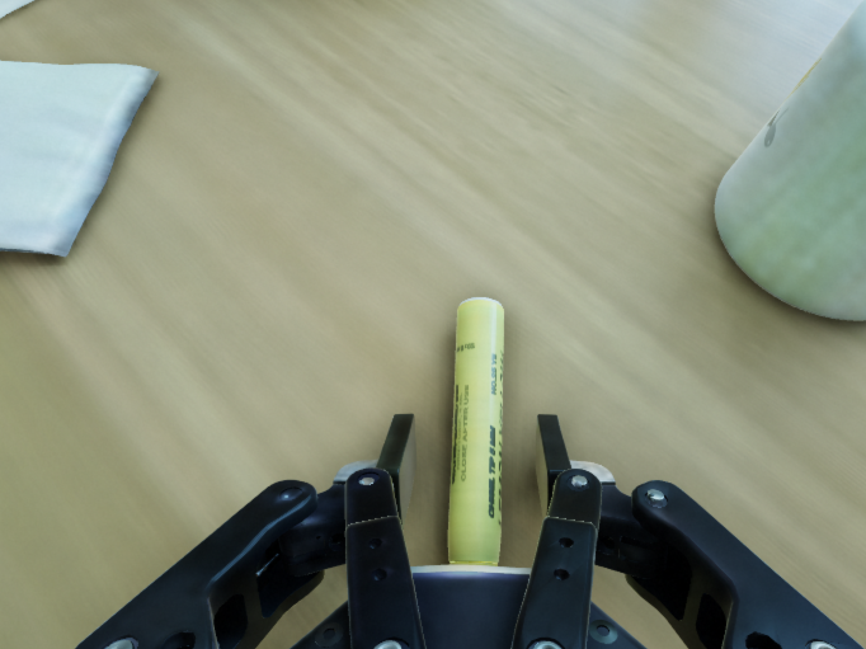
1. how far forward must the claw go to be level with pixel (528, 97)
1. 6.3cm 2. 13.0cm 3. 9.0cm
2.
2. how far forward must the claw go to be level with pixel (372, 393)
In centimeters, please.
1.6cm
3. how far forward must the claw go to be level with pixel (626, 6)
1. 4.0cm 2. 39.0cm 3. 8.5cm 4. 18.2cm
4.
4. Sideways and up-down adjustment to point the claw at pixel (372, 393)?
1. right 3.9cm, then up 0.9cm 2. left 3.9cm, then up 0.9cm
2.
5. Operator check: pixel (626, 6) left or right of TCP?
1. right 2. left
1.
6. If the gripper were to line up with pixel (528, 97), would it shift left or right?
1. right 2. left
1.
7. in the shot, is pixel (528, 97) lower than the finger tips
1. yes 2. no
2.
